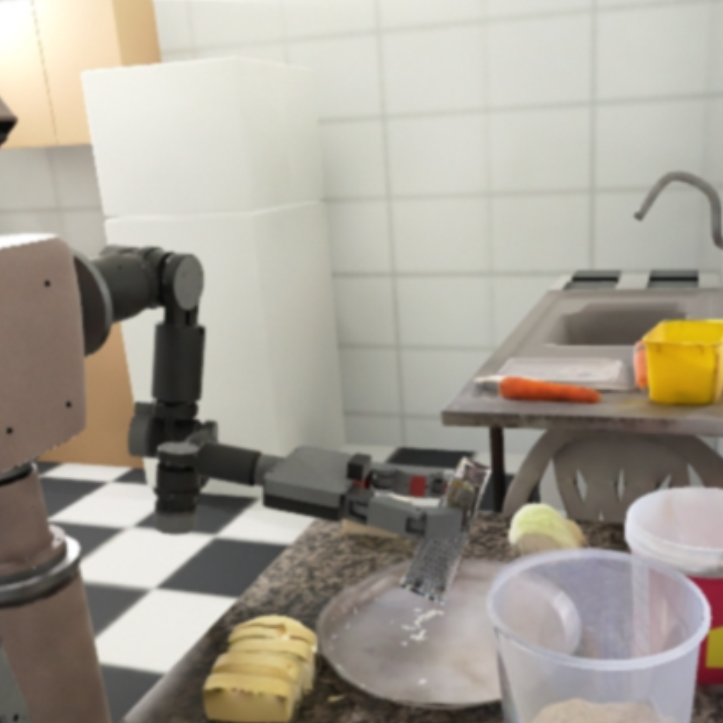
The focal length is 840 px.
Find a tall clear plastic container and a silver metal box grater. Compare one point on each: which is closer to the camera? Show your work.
Tall clear plastic container: pixel (574, 690), depth ≈ 71.4 cm
Silver metal box grater: pixel (425, 574), depth ≈ 111.5 cm
Compare the depths: 71.4 < 111.5
Closer: tall clear plastic container
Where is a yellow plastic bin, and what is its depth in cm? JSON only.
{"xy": [695, 374], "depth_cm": 137.4}
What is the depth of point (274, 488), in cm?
108.7
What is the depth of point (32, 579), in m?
1.078
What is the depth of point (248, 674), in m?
0.973
